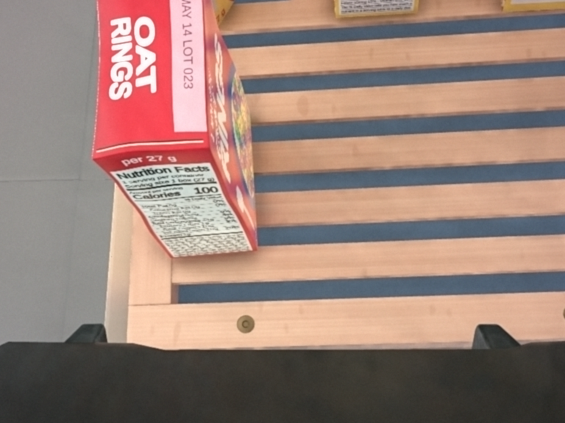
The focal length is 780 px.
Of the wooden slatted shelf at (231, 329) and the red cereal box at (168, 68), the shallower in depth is the red cereal box.
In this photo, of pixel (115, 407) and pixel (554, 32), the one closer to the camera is pixel (115, 407).
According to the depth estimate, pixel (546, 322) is 13.5 in from the camera.
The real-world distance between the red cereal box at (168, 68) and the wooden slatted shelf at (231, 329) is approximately 5.5 in.
